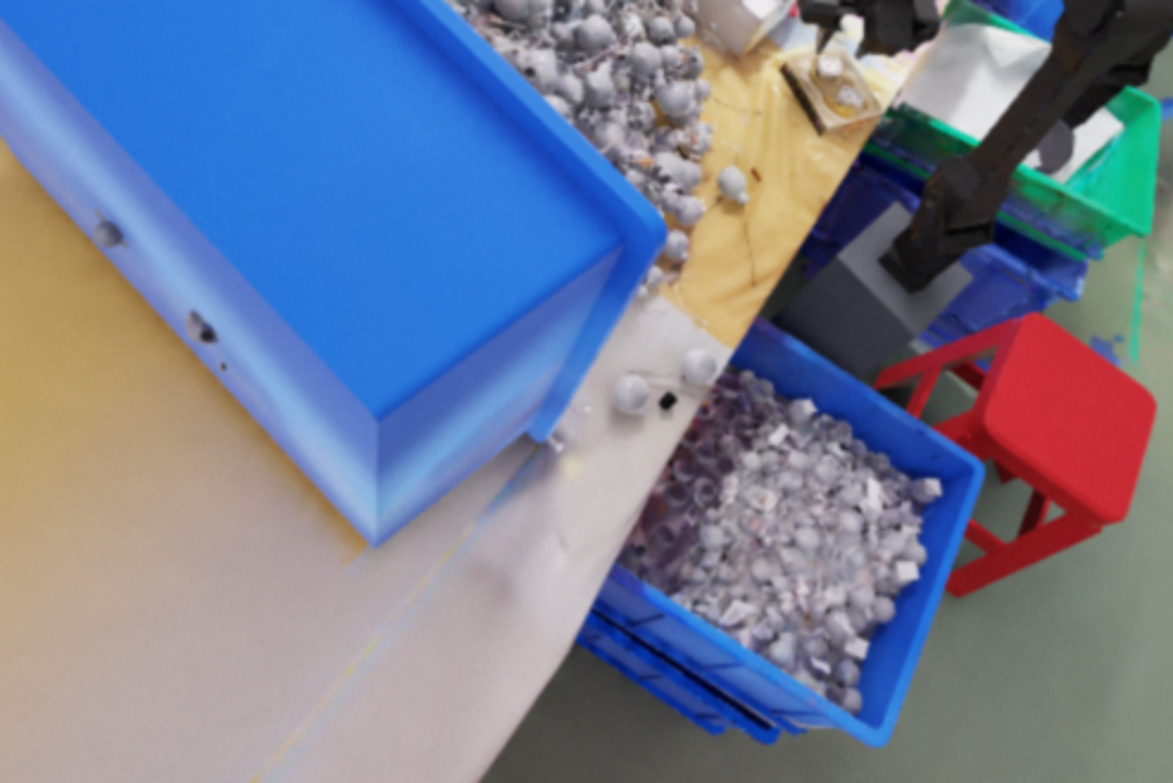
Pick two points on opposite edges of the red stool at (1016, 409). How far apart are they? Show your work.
Physical size ≈ 39.7 cm
Endpoints: (985, 328), (1070, 546)
Size in the image = √((1070 − 985)² + (546 − 328)²) = 234 px
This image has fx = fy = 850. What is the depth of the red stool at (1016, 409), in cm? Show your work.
Depth = focal length × physical size / size in the image = 850 × 39.7 / 234 = 144.2 cm
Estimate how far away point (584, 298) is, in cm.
54.9
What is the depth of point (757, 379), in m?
1.22
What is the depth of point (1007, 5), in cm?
192.6
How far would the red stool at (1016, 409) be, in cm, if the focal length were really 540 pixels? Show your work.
Depth = focal length × physical size / size in the image = 540 × 39.7 / 234 = 91.6 cm
